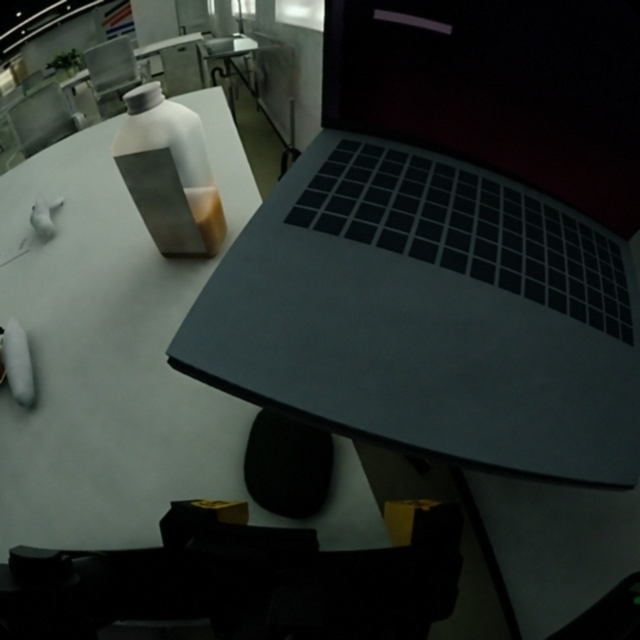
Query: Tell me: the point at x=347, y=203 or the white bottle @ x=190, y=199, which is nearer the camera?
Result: point at x=347, y=203
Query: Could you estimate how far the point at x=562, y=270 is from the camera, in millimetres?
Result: 172
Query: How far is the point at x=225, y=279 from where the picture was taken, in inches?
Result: 6.8
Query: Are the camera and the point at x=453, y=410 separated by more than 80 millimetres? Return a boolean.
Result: True
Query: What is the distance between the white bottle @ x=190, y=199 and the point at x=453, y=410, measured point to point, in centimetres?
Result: 29.5
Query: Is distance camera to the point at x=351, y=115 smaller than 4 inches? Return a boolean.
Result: False
